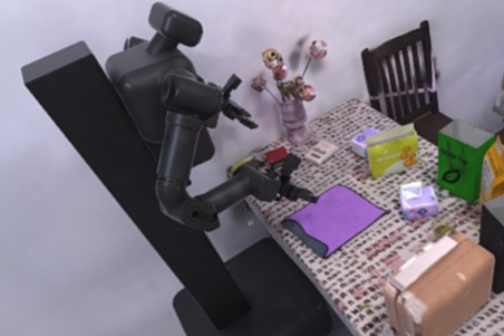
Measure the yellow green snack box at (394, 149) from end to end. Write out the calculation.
Actual size: about 20.3 cm
Endpoints: (368, 158), (417, 143)
Size in the image = sqrt((417 - 368)^2 + (158 - 143)^2) = 51 px
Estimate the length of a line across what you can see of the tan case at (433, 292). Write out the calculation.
Actual size: about 33.6 cm
Endpoints: (393, 328), (483, 249)
Size in the image = sqrt((483 - 393)^2 + (328 - 249)^2) = 120 px
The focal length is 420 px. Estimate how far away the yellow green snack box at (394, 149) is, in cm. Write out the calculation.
Distance = focal length * actual size / size in the image = 420 * 20.3 / 51 = 167.2 cm
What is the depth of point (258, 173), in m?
1.315
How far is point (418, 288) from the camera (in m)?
1.081
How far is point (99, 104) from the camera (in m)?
1.141
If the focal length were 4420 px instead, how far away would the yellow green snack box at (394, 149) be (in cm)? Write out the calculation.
Distance = focal length * actual size / size in the image = 4420 * 20.3 / 51 = 1759.3 cm
